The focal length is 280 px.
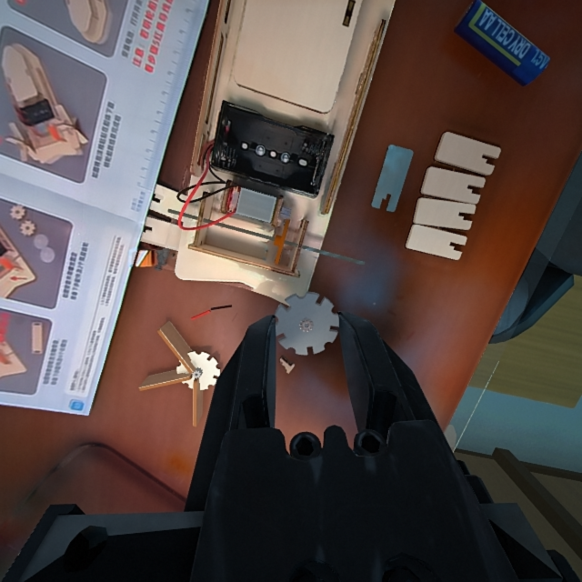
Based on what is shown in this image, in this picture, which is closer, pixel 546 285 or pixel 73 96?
pixel 73 96

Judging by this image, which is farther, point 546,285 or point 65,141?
point 546,285

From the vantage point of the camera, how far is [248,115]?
0.151 meters

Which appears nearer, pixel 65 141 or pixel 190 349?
pixel 65 141

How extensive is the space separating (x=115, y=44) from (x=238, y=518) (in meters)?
0.197

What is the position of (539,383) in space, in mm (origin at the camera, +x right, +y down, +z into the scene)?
(481, 179, 546)

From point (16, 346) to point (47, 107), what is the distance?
0.446 ft

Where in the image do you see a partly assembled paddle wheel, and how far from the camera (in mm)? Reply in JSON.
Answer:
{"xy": [200, 376], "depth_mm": 183}

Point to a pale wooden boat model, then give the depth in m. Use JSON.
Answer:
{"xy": [262, 180], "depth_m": 0.156}

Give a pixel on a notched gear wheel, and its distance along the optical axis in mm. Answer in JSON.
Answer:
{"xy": [308, 320], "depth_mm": 119}

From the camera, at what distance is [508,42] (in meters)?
0.139

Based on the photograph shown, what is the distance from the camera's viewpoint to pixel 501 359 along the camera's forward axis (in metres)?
0.532

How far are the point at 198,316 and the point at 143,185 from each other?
0.083m

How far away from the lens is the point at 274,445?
44 millimetres

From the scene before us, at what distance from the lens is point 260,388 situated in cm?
7.3

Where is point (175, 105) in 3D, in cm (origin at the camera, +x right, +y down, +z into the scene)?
(-6.1, -9.8, 14.9)

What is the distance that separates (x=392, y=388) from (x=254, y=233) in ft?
0.367

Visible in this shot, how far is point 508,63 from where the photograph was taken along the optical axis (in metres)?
0.145

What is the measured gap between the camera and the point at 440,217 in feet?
0.558

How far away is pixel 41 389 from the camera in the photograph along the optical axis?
183 millimetres
